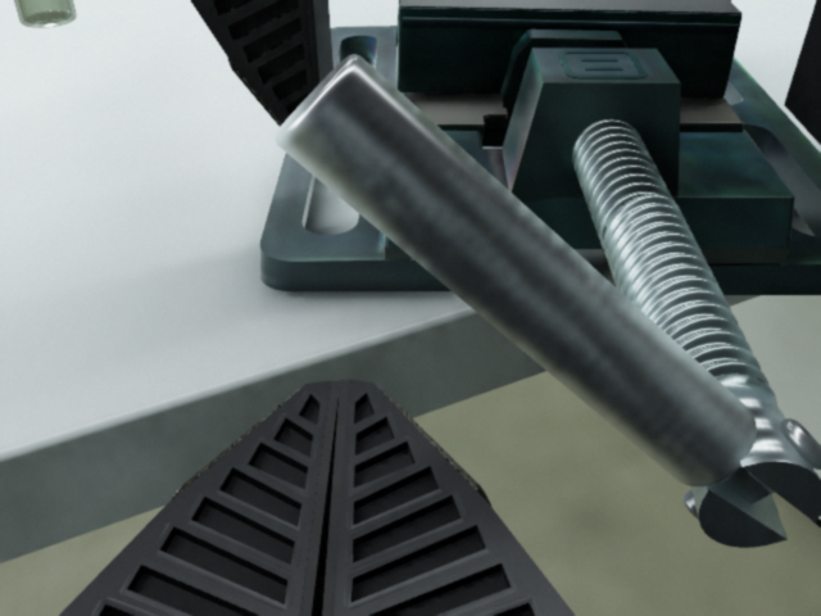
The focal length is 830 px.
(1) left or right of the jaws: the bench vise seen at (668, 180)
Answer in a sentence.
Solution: With the gripper as reference, the bench vise sits to the right.
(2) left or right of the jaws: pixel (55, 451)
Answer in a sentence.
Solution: With the gripper as reference, pixel (55, 451) sits to the left.
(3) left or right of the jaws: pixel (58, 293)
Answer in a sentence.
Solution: With the gripper as reference, pixel (58, 293) sits to the left.
